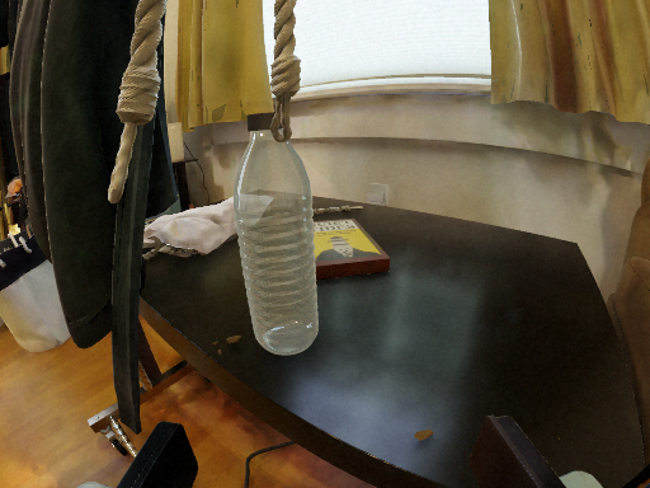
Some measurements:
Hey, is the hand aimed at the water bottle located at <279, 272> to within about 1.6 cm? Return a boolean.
false

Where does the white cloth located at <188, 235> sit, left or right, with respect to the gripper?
left

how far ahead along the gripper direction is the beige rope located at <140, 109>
about 2.1 cm

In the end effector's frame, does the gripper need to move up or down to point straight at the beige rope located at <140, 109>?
up

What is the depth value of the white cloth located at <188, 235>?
about 43.4 cm

